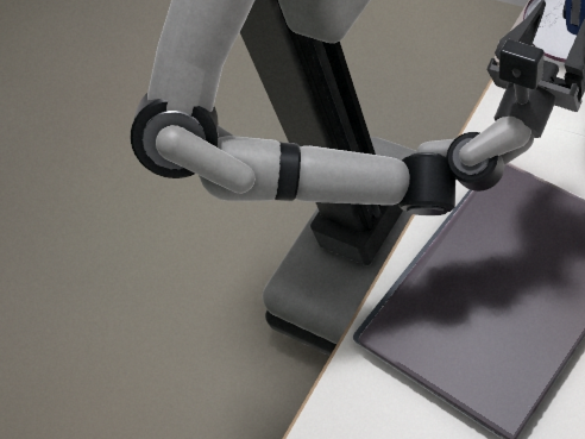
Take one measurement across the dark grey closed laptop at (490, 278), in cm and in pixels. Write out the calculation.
Physical size ≈ 23.8 cm
Edges: (430, 238), (582, 340)
Size in pixels = √((582 - 430)² + (340 - 238)²) = 183 px
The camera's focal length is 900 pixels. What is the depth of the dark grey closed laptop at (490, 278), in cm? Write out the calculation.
Distance = focal length · physical size / size in pixels = 900 · 23.8 / 183 = 117.0 cm
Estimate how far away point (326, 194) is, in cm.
97.9
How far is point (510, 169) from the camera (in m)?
1.23
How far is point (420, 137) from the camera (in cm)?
226.6
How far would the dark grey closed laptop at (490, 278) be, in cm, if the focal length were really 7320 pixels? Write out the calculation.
Distance = focal length · physical size / size in pixels = 7320 · 23.8 / 183 = 952.0 cm
